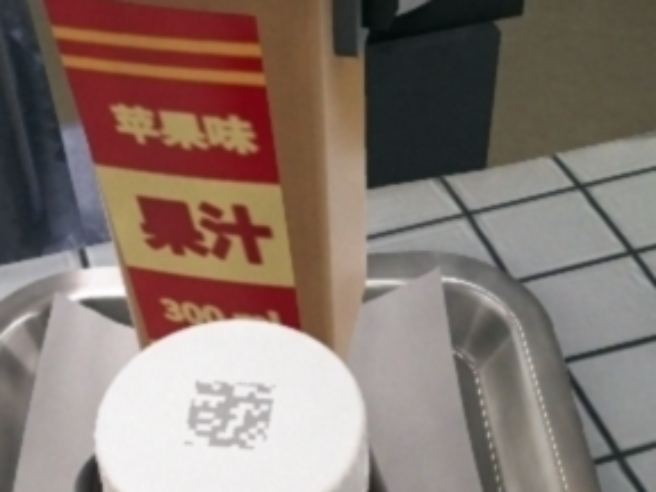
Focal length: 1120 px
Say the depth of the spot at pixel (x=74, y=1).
The depth is 0.191 metres.
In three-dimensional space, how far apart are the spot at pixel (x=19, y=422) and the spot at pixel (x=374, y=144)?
About 0.253 metres.
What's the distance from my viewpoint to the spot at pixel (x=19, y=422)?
I'd say 0.348 metres.
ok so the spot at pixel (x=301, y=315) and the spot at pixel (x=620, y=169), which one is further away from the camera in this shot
The spot at pixel (x=620, y=169) sits farther back.
